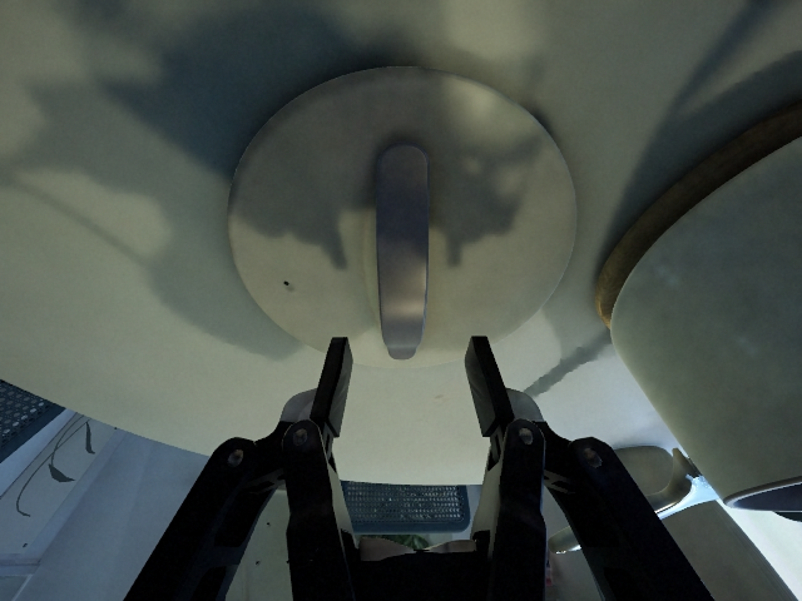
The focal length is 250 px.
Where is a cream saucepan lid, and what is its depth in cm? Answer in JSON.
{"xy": [432, 228], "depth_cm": 12.9}
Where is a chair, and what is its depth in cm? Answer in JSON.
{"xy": [379, 526], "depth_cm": 81.1}
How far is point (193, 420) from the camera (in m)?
0.352
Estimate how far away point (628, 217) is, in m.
0.146
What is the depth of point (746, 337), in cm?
9.1
